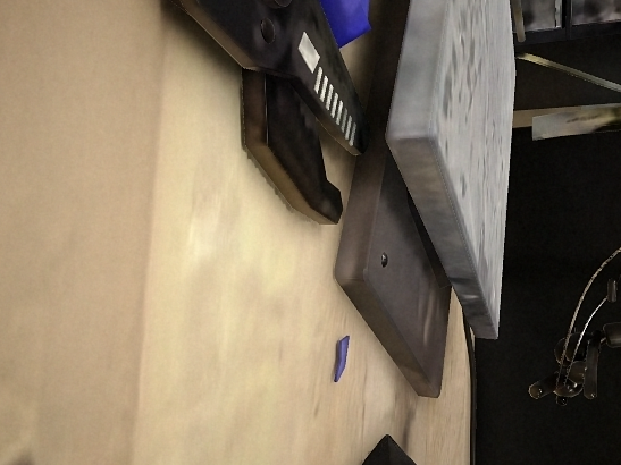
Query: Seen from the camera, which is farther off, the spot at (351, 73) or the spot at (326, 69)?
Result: the spot at (351, 73)
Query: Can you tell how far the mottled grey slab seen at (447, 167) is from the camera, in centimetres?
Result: 11.8cm
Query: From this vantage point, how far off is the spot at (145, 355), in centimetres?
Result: 7.3cm
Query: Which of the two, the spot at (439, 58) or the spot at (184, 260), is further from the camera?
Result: the spot at (439, 58)
